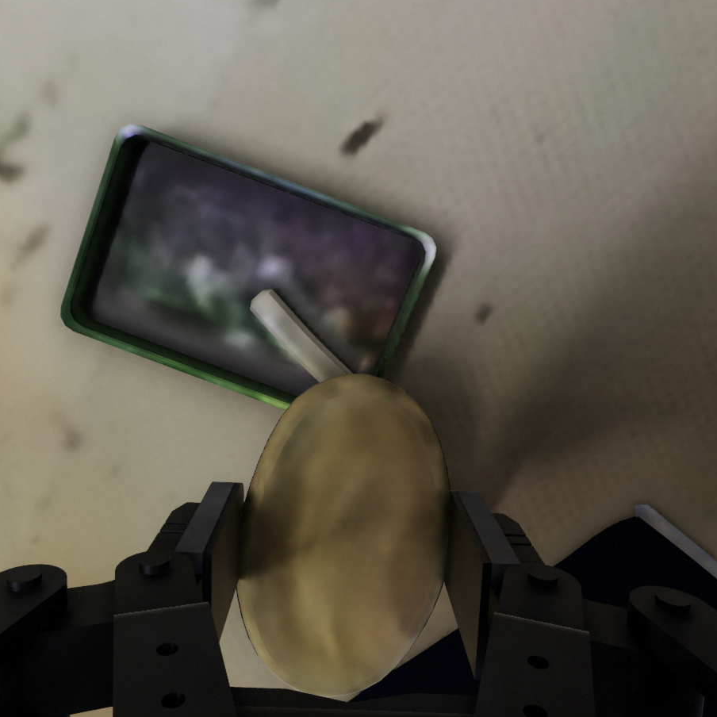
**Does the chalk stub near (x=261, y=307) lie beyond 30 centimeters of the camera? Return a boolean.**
false

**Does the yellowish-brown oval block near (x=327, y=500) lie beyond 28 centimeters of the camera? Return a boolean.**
false

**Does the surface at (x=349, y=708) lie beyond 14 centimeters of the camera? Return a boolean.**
false

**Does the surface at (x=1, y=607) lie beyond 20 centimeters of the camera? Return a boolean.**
false

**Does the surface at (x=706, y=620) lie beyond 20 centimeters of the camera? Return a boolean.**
false

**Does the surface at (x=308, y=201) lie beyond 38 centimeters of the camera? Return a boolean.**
false

